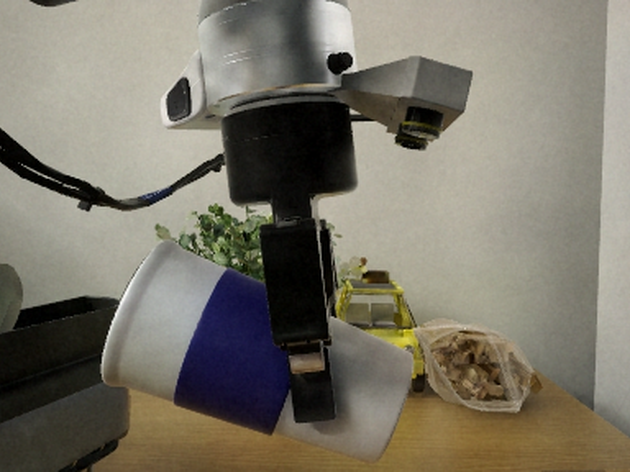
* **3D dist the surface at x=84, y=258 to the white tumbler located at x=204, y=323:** 729 mm
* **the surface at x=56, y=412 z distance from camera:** 416 mm
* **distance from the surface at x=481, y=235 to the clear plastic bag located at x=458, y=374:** 328 mm
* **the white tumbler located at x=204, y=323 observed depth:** 354 mm
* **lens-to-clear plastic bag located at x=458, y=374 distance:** 760 mm
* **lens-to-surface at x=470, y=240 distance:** 1031 mm
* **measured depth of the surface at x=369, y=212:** 1026 mm
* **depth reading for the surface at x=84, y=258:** 1024 mm
